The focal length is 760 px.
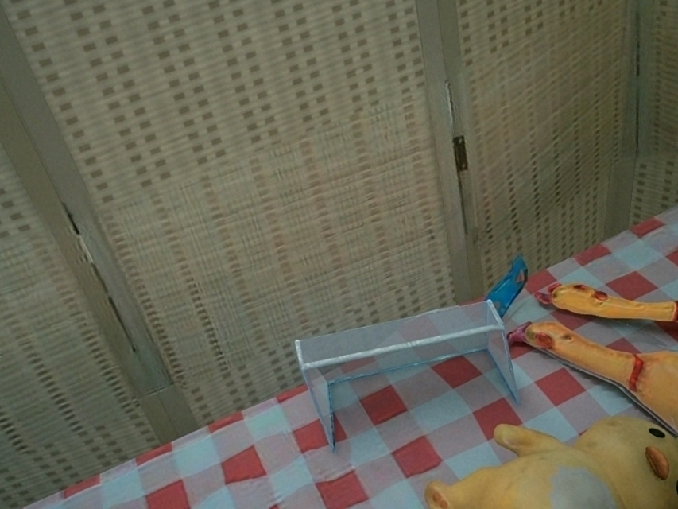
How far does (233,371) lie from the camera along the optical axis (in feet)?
3.614

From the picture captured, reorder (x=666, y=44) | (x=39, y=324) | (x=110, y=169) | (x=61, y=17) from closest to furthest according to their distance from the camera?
(x=61, y=17) < (x=110, y=169) < (x=39, y=324) < (x=666, y=44)

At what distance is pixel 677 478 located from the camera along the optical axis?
60.2 centimetres

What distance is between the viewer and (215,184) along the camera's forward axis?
3.146 feet

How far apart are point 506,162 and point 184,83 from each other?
0.531 m

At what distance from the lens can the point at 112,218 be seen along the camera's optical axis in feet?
3.018

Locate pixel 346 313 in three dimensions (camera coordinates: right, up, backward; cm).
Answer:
(1.2, -8.9, -114.7)

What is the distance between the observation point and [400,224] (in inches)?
43.91

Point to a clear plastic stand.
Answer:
(372,341)

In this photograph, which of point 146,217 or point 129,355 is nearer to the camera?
point 146,217

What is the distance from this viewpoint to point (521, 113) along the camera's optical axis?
3.791ft

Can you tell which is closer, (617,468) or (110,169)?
(617,468)

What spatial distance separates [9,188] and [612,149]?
39.43 inches

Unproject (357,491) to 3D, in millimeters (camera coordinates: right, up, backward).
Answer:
(18, -231, -742)

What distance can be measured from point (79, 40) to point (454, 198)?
0.566m

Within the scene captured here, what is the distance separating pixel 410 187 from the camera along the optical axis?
1.093 meters

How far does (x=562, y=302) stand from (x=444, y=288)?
0.357 meters

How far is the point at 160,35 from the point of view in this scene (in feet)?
2.788
